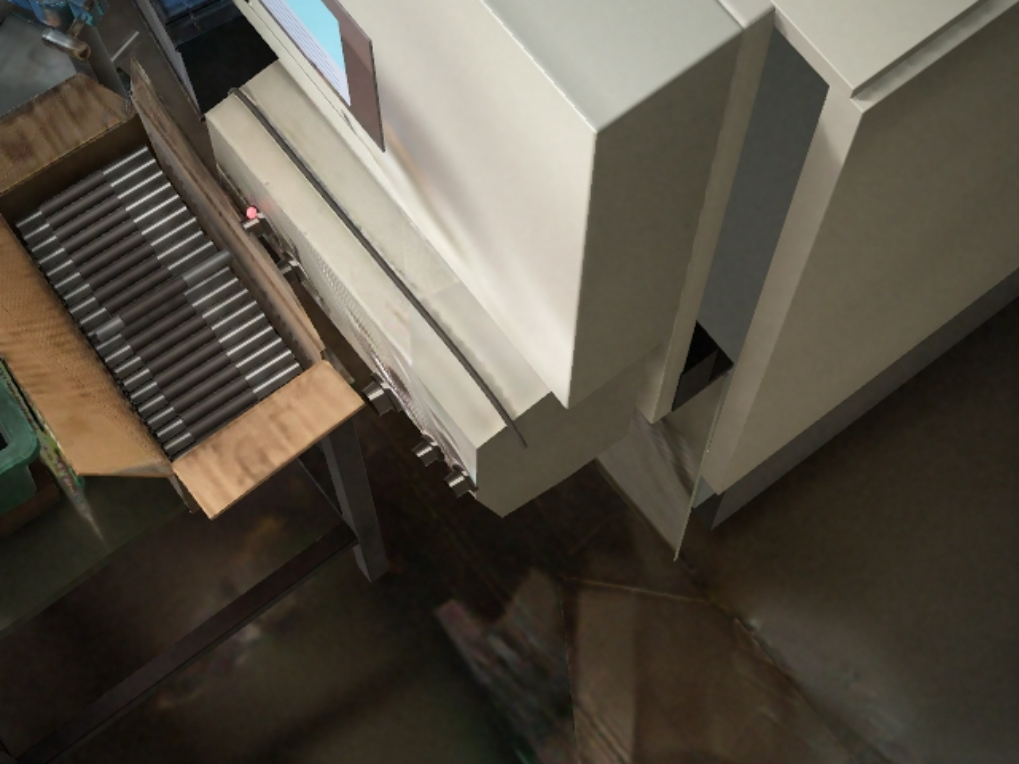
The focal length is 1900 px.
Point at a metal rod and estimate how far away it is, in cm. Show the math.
Pixel: (180, 229)
Edge pixels: (65, 300), (197, 219)
Apparent size = sqrt((197 - 65)^2 + (300 - 219)^2) = 155 px
True size: about 12.9 cm
Depth = focal length * true size / apparent size = 1900 * 12.9 / 155 = 158.1 cm
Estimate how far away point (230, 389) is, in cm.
156.1
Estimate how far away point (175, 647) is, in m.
2.071
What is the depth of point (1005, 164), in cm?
130.7
